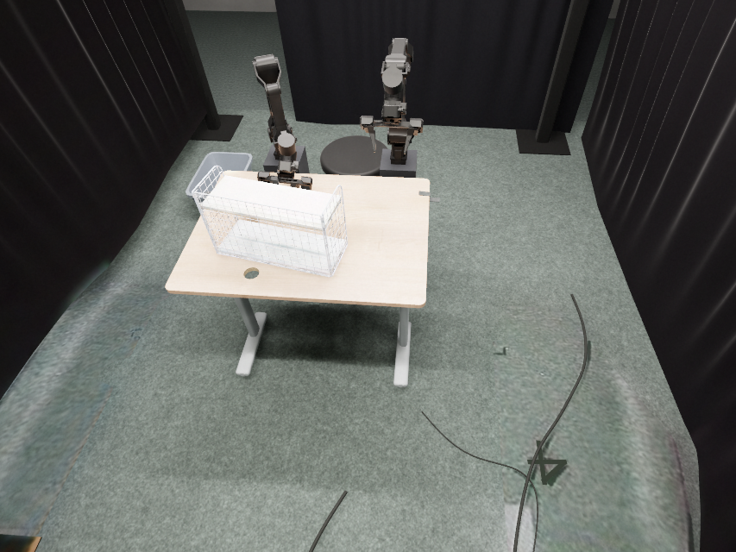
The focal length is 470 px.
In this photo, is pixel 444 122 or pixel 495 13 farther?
pixel 444 122

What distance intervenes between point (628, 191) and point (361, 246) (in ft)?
4.88

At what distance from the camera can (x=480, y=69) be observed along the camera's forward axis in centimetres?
284.5

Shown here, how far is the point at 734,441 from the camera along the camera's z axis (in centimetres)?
148.5

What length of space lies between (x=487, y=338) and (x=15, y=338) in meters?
1.91

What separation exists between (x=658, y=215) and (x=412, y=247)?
3.891 feet

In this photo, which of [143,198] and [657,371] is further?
[143,198]

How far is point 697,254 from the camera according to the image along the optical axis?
1.69m

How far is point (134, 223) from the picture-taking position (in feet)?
7.83

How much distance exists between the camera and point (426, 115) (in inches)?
123.19

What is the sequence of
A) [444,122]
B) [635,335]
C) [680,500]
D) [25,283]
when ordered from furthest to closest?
[444,122] > [635,335] > [25,283] > [680,500]

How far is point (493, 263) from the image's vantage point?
7.674 feet

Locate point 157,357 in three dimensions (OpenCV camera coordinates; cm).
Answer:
(-91.8, 35.6, 206.5)

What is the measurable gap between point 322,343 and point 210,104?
76.40 inches

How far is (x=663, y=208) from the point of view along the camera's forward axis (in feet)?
6.25

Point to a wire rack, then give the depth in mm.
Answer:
(284, 255), 1492 mm

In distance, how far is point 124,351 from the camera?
82.40 inches

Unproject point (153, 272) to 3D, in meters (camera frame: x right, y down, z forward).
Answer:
(-1.088, -0.020, 2.397)
